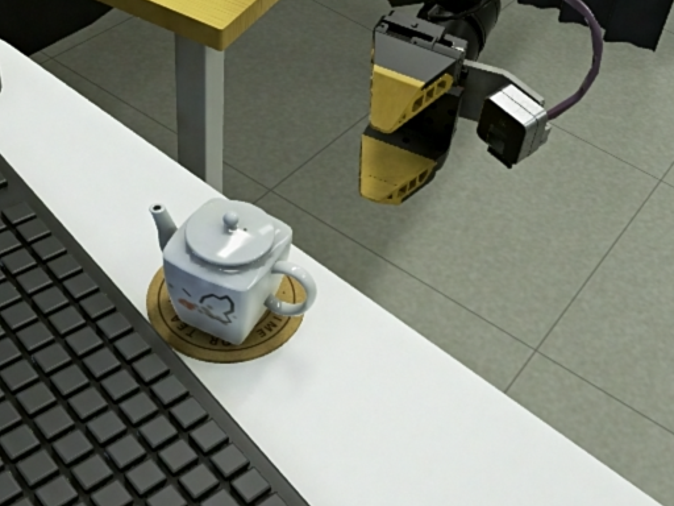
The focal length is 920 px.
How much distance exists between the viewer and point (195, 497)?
1.621 ft

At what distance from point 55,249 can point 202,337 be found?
10.8 cm

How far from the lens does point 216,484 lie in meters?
0.500

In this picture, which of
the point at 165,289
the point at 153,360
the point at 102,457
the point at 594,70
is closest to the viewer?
the point at 102,457

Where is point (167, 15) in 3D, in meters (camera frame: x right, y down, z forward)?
(-0.157, -0.222, 0.875)

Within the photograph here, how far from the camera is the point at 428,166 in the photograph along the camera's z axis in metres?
0.680

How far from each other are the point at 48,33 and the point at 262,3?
4.170 feet

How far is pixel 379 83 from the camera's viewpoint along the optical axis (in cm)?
59.3

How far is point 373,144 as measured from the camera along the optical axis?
0.687 metres

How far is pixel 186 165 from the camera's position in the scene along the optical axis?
1.141m

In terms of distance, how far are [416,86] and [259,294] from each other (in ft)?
0.546

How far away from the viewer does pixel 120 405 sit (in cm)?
52.7

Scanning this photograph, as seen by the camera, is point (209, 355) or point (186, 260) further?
point (209, 355)

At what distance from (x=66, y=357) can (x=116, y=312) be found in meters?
0.040

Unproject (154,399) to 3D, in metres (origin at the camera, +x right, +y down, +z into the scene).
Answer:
(-0.101, 0.082, 0.538)

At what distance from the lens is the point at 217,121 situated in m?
1.105

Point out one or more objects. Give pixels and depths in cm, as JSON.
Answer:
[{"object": "teapot lid", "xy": [249, 233], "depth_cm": 54.1}, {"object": "white teapot", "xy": [217, 298], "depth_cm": 53.9}, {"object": "keyboard", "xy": [1, 307], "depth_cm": 56.7}]
